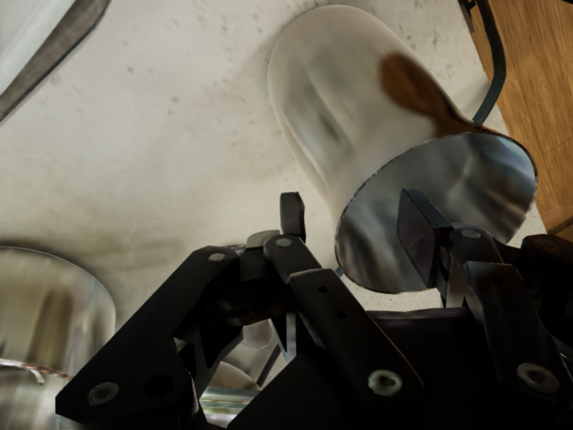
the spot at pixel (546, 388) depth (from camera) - 7 cm
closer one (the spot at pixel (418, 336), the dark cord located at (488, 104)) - The spot at pixel (418, 336)
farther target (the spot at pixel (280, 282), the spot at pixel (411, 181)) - The spot at pixel (411, 181)
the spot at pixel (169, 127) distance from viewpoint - 29 cm
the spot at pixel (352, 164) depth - 16 cm
